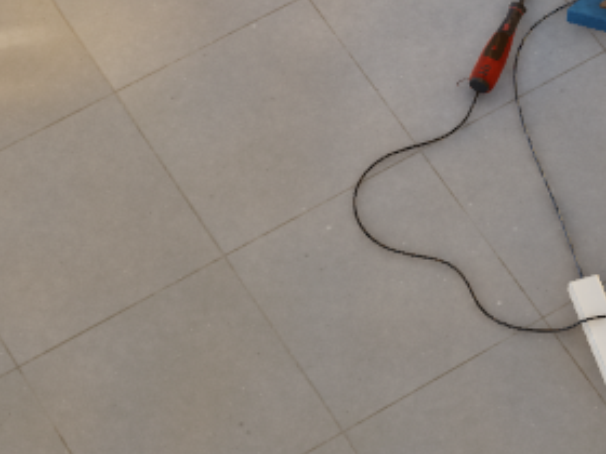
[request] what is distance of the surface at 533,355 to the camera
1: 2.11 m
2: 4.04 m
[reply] 2: 4.04 m
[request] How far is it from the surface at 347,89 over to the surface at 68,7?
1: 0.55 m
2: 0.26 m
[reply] 1: 0.55 m
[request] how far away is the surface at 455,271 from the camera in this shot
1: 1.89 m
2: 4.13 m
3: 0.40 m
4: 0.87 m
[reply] 2: 4.13 m
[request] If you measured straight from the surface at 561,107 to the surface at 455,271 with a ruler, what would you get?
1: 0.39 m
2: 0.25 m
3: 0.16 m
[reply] 1: 0.39 m
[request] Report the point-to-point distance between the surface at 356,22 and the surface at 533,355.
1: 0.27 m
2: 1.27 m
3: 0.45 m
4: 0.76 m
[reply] 4: 0.76 m
